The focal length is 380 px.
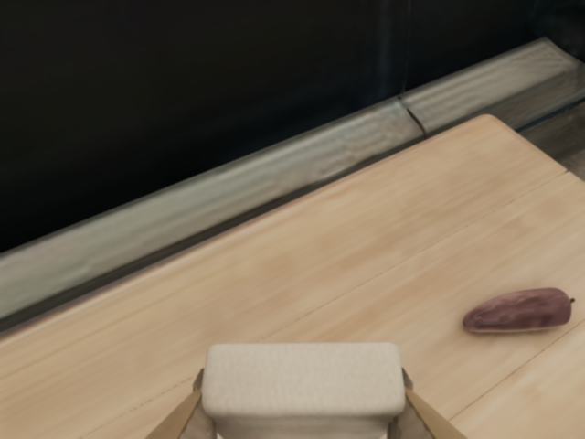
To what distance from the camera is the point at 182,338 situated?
398 mm

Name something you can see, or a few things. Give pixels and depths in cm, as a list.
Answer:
- pepper (553, 312): 37.1 cm

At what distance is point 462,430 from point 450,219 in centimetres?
23.8

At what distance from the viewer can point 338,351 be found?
0.134m

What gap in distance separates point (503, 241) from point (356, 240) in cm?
17.6

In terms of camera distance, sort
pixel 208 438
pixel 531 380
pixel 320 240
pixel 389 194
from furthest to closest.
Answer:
1. pixel 389 194
2. pixel 320 240
3. pixel 531 380
4. pixel 208 438

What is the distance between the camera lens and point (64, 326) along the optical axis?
0.409 metres

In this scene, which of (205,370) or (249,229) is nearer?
(205,370)

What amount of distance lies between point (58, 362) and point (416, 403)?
1.292 ft

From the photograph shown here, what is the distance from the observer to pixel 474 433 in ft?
1.122

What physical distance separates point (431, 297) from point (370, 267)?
7.4cm

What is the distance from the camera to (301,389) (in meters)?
0.127

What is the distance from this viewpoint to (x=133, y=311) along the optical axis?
16.43 inches

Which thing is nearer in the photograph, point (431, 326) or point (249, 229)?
point (431, 326)

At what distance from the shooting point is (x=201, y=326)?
1.332ft

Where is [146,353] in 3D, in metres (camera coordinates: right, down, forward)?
(-0.150, 0.138, 0.390)

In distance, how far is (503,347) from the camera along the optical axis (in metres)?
0.385

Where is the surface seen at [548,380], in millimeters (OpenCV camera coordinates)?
(248, 156, 366)
